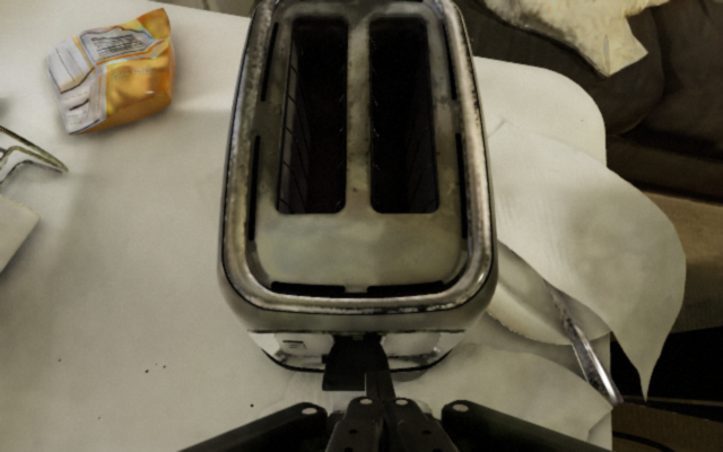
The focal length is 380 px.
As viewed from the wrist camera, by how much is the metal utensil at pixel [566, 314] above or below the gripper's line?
up by 8 millimeters

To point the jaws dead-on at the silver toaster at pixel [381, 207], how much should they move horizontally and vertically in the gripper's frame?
right by 9 millimeters, up by 101 millimeters

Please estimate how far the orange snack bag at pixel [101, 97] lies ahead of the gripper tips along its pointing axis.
217 millimeters

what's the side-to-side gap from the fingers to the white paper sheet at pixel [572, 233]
right by 192 millimeters

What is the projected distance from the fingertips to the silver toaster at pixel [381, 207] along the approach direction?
141 millimeters

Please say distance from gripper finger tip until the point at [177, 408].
236 millimeters

